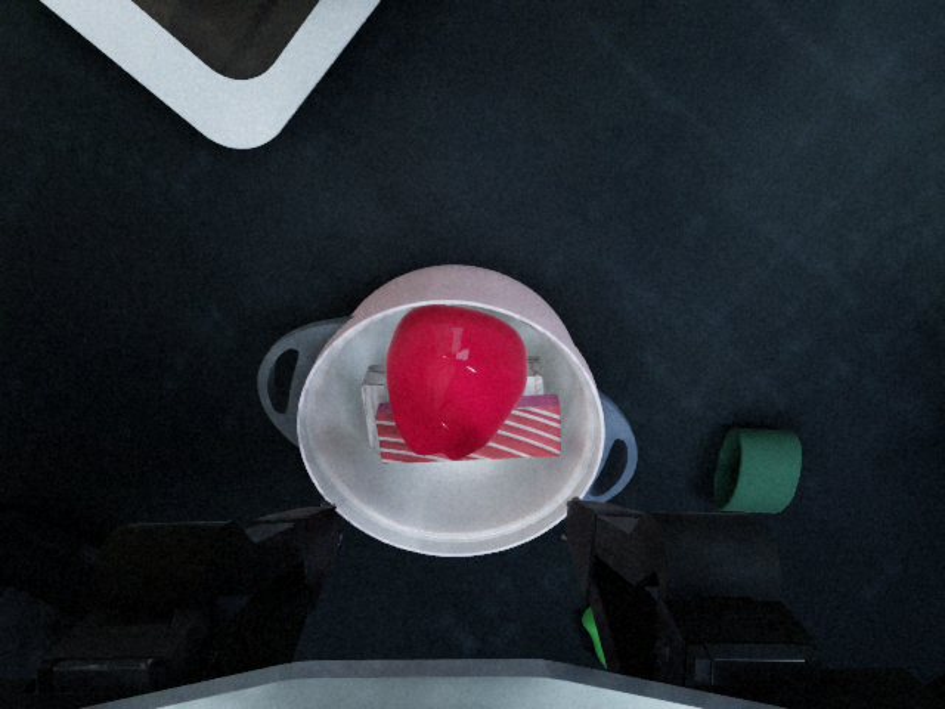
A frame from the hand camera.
Operator: Where's the spot at (90, 16) relative to the claw, left or right?
Robot: left
Operator: tool tip to the red apple, distance please
Report lengths in mm.
Robot: 52 millimeters
Operator: what's the forward distance to the spot at (892, 520) from the fingertips along the gripper's pointing direction
Report lengths in mm.
Robot: 145 millimeters
